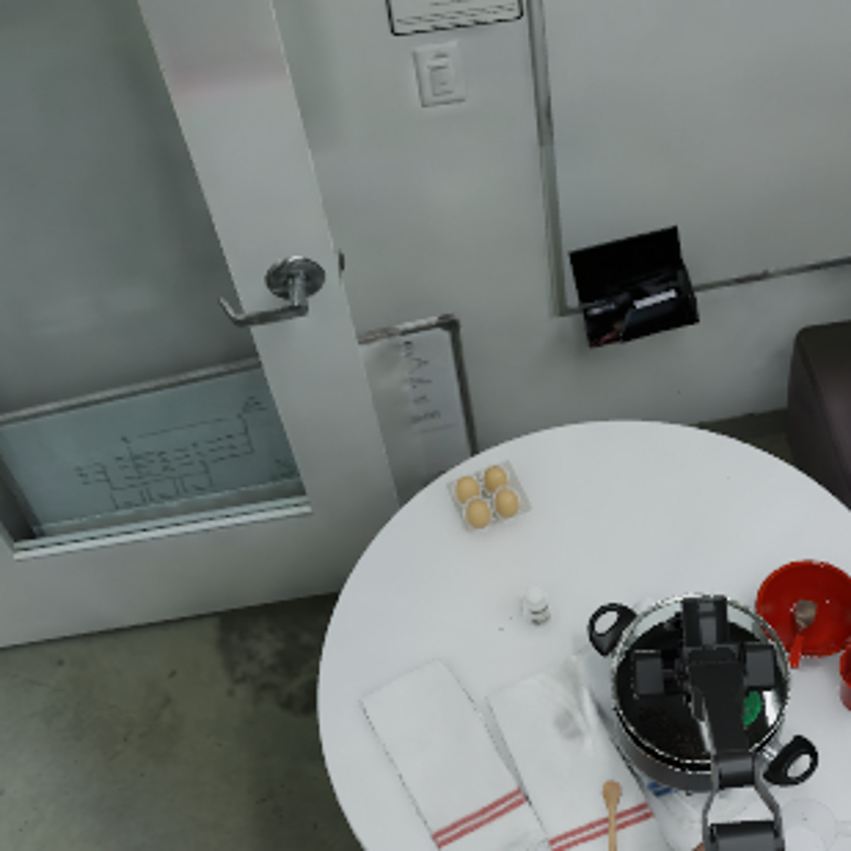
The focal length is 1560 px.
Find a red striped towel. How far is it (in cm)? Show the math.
Position in the image: (538, 720)
Edges: (531, 805), (622, 760)
Span in pixels = sqrt((622 - 531)^2 + (805 - 760)^2) = 102 px
Physical span ≈ 14.4 cm
Depth = focal length * physical span / span in pixels = 1560 * 14.4 / 102 = 220.2 cm
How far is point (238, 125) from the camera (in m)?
2.18
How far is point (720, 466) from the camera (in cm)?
251.0
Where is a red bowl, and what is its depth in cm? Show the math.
Position in the image: (824, 632)
Edges: (782, 565), (845, 647)
Span in pixels = sqrt((845 - 782)^2 + (647 - 565)^2) = 103 px
Physical span ≈ 15.2 cm
Depth = focal length * physical span / span in pixels = 1560 * 15.2 / 103 = 230.2 cm
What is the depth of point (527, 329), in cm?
296.4
